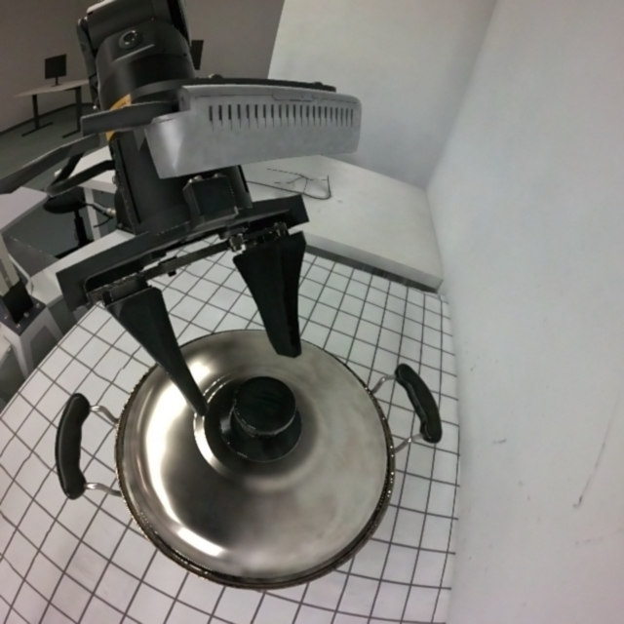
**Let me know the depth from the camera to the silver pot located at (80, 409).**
17.7 cm

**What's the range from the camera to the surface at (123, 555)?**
21.1 cm

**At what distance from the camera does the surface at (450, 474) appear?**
35.5 cm

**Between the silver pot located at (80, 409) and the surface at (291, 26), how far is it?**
128.8 cm

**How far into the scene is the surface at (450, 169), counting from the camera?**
83.5 cm

